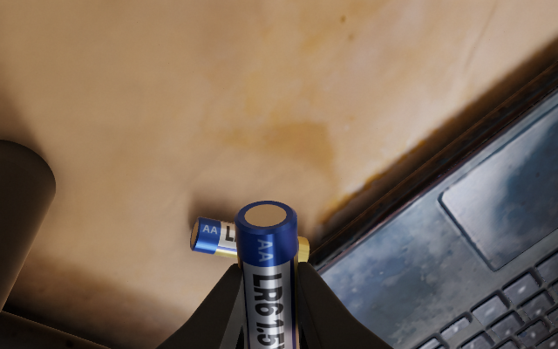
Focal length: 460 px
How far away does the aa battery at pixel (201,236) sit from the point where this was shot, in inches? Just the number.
7.2
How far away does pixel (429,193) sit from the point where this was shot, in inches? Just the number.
7.6
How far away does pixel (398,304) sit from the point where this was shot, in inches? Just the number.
8.8
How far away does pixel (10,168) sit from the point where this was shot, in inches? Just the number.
5.9
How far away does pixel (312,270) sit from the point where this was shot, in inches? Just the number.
4.1
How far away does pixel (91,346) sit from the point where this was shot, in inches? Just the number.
7.8
